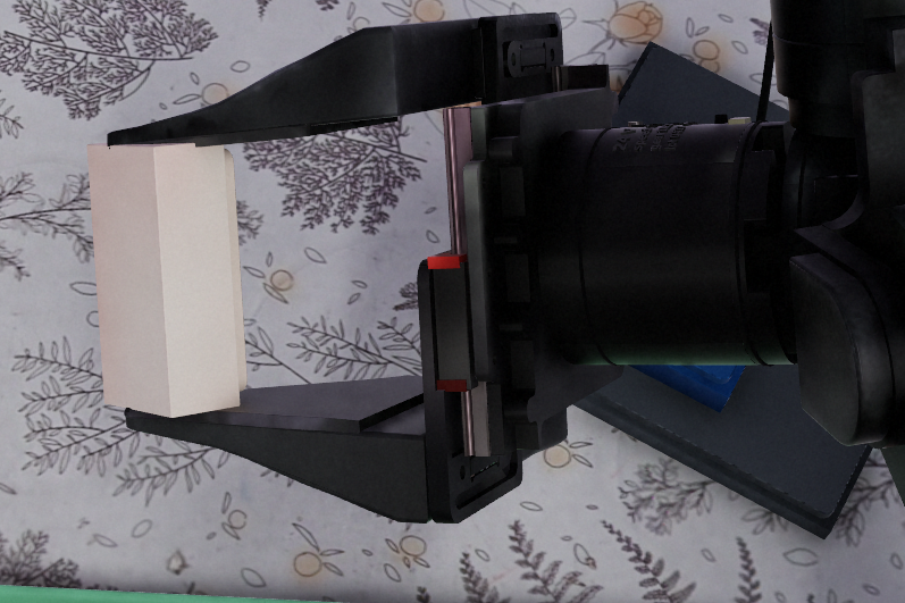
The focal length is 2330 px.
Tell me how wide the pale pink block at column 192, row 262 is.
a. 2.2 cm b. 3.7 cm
b
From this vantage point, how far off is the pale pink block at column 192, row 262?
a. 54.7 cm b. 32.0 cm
a
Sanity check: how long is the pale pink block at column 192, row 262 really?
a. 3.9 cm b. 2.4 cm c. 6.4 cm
c
